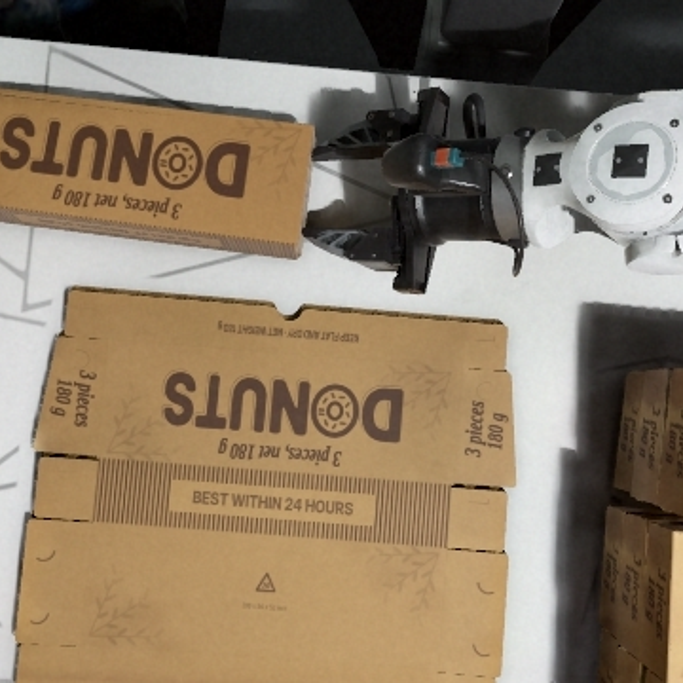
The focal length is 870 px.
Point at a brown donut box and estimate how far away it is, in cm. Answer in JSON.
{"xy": [110, 145], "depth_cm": 66.0}
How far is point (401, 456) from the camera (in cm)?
68.4
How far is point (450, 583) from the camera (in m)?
0.677
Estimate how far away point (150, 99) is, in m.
0.714
